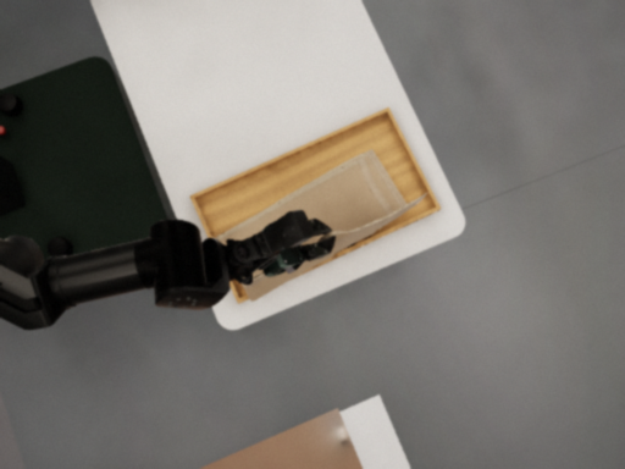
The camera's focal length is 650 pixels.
What's the camera depth reading for pixel (173, 186)? Answer in a sentence. -> The depth is 4.8 ft.
Say the depth of the wooden tray at (333, 153). Tell me briefly. -> 4.8 ft.
Check whether pixel (119, 137) lies at a greater depth than pixel (469, 239). Reply YES or NO. -> NO
I'm trying to figure out if pixel (103, 16) or pixel (542, 299) is closer to the camera. Which? Answer in a sentence. -> Pixel (103, 16) sits closer.
Range to pixel (110, 401)? Answer in a sentence. -> It's about 6.9 ft away.
Report the depth value at pixel (443, 128). Tell me briefly. -> Looks like 7.6 ft.
